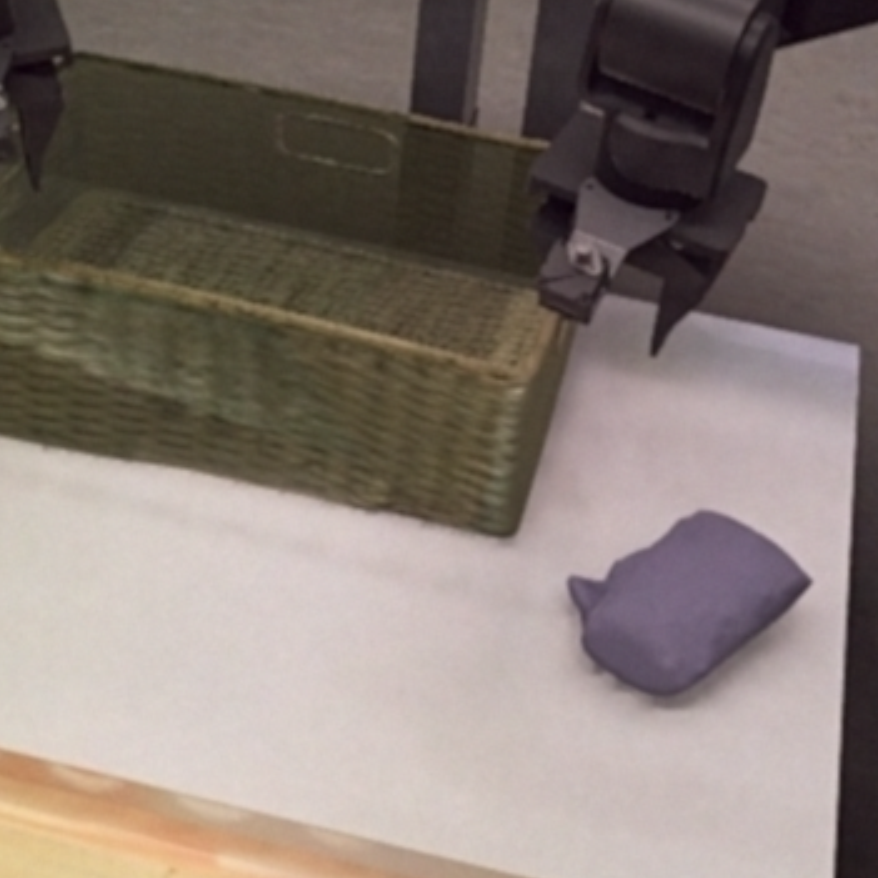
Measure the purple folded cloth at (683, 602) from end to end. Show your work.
Real size ≈ 11.8 cm
Opposite edges: (585, 654), (785, 550)
Size in pixels = √((785 - 585)² + (654 - 550)²) = 225 px
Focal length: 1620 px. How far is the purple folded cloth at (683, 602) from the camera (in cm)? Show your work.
Depth = focal length · real size / size in pixels = 1620 · 11.8 / 225 = 85.0 cm
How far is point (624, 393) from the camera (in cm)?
104.8
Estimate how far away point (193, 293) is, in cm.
86.4
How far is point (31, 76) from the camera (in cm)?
80.0
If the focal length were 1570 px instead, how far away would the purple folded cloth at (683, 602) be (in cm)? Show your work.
Depth = focal length · real size / size in pixels = 1570 · 11.8 / 225 = 82.3 cm
